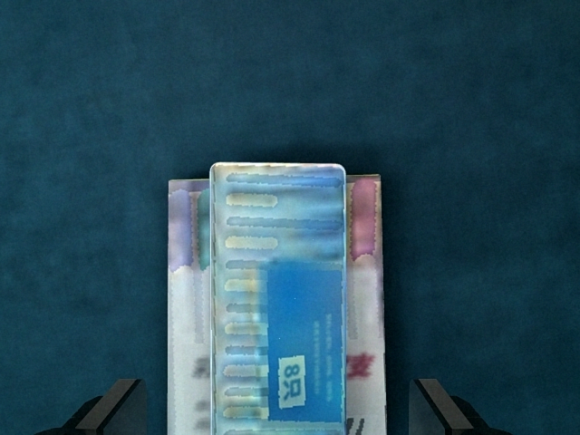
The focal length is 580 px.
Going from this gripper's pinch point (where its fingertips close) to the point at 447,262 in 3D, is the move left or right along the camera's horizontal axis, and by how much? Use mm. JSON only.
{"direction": "right", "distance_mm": 73}

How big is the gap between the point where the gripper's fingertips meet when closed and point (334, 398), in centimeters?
6.6

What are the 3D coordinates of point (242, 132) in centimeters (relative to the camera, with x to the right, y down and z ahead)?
(-2.1, -3.7, 25.1)

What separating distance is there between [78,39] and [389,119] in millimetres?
139

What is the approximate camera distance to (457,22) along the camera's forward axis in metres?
0.25

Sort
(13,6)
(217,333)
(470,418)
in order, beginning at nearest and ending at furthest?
(470,418) → (217,333) → (13,6)

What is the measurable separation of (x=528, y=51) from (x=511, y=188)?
6.0 centimetres

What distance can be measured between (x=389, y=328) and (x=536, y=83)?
12.5 cm

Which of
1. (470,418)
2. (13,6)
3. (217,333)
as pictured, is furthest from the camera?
(13,6)

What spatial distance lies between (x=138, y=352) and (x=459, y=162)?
6.48 inches

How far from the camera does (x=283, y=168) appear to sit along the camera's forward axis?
22.3 cm

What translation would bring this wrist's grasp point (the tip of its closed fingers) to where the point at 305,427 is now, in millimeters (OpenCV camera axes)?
(10, 28, 61)

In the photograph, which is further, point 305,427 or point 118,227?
point 118,227

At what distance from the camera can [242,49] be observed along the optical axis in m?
0.25

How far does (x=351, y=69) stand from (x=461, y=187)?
7.1cm

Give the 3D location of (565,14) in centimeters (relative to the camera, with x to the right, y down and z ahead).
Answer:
(11.9, -8.8, 24.9)

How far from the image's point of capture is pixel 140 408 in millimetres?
159

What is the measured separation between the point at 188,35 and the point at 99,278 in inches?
4.44

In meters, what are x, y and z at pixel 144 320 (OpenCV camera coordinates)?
(-0.064, 0.046, 0.255)

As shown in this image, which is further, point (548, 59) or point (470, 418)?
point (548, 59)

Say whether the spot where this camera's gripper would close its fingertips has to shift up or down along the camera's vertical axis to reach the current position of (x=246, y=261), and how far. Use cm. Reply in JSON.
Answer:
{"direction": "up", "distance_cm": 3.9}

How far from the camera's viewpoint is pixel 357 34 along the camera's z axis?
249 millimetres

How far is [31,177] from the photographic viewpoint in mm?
251

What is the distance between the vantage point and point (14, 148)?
0.25 m

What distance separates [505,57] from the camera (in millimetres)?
250

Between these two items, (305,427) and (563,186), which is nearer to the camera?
(305,427)

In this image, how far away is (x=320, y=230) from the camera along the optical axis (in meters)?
0.22
